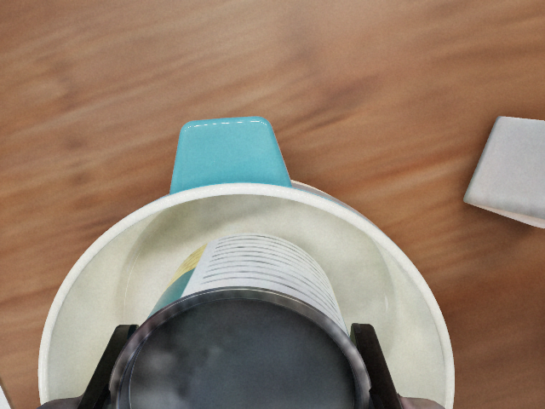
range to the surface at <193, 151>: 13.0 cm
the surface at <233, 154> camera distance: 13.0 cm
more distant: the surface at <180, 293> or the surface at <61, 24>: The surface at <61, 24>
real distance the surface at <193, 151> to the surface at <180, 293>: 4.0 cm
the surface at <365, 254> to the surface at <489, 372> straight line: 7.8 cm
